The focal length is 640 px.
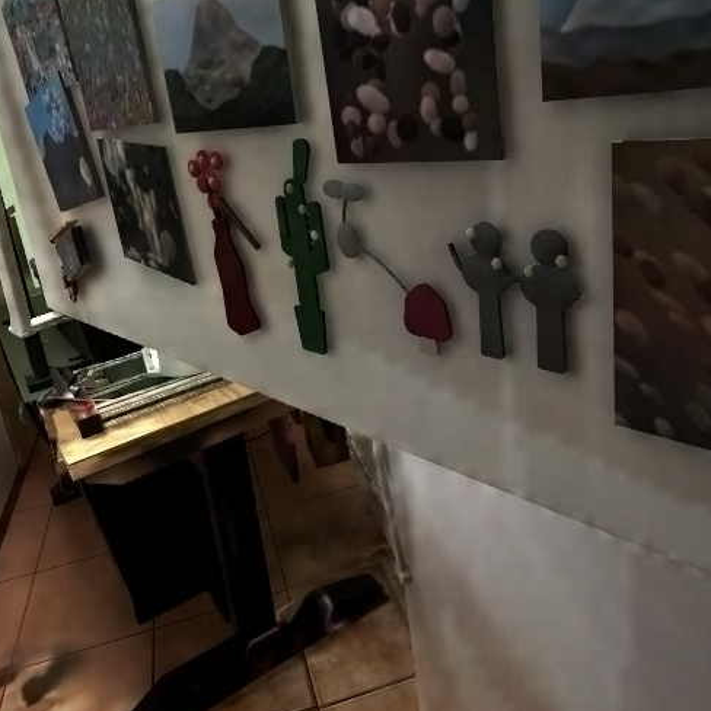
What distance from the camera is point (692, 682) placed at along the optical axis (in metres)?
0.385

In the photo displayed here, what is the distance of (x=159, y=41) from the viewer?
0.322 meters

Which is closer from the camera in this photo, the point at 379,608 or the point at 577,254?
the point at 577,254

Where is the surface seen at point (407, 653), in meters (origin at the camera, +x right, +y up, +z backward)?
(0.112, -0.668, -1.564)

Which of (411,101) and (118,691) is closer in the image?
(411,101)

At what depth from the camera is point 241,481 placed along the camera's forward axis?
1.365m

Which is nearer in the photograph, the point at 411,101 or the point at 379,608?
the point at 411,101

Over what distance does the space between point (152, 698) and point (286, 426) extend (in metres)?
0.625

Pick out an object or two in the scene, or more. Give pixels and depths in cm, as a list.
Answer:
- dark grey decoration (539, 281): 22.8 cm
- red vase magnet (235, 277): 35.9 cm

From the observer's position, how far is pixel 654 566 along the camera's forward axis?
38.8cm

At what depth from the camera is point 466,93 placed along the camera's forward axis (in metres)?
0.218

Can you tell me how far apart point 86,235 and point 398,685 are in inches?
51.89

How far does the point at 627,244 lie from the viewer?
20.3 centimetres

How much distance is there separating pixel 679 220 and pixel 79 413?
115.5 centimetres

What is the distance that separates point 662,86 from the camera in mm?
177

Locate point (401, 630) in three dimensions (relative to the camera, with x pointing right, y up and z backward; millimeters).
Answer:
(103, -641, -1623)

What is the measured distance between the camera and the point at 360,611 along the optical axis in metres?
1.666

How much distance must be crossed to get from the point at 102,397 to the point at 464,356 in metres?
1.114
